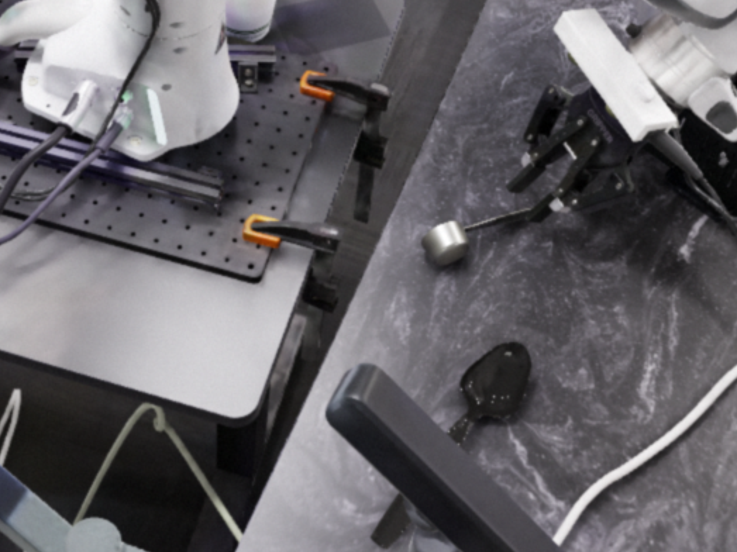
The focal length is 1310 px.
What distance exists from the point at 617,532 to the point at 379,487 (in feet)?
0.681

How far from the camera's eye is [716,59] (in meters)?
1.135

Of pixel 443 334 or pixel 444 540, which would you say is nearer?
pixel 444 540

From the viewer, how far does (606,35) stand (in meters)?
1.142

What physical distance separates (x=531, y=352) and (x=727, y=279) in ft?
0.726

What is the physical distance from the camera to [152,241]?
4.371 feet

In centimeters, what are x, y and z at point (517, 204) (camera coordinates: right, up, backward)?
(14.8, 7.0, -131.5)

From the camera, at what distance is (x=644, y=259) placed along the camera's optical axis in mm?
1294

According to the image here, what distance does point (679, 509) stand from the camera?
114.8 centimetres

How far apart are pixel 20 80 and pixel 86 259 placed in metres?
0.240

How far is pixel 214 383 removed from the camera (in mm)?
1267

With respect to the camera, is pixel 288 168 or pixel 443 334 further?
pixel 288 168

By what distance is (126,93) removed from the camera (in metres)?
1.292

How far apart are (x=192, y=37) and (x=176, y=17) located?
34 millimetres

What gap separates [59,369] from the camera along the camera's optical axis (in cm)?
126.1

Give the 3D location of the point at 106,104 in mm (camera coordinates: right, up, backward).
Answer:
(-266, 174, -1330)

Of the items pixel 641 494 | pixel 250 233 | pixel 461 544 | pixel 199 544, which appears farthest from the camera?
pixel 199 544
